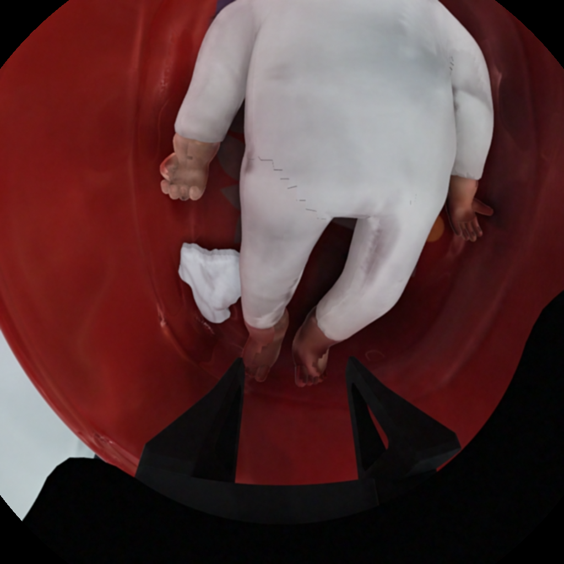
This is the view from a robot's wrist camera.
**How much more distant from the viewpoint is the point at [159, 129] than the point at [220, 465] in millimeters?**
114

**how far away is the white cloth near [221, 292] from the camera in this shot
Give it in millimeters.**
255

**What's the distance to the baby doll near [362, 113] from the camera position in millimeters?**
101

**Say the depth of the point at [133, 296]. Give it in millimeters.**
228

